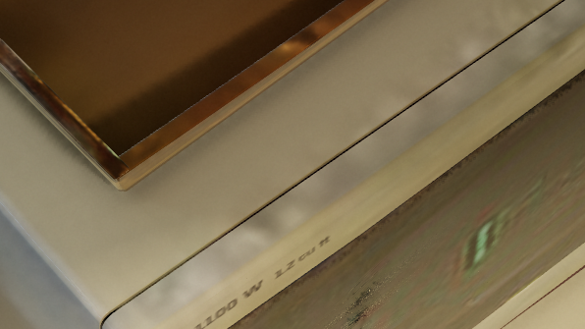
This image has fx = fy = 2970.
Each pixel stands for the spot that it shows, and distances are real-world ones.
The spot at pixel [67, 198] lies at a distance from the spot at pixel [160, 23] of about 0.10m.
Comparing how far the spot at pixel [160, 23] and the spot at pixel [568, 294] are from the camera, the nearer is the spot at pixel [160, 23].
The nearer to the camera, of the spot at pixel [67, 198] and the spot at pixel [562, 301], is the spot at pixel [67, 198].
The 3D distance between the spot at pixel [312, 153] and the spot at pixel [562, 301] comes to 0.35m.
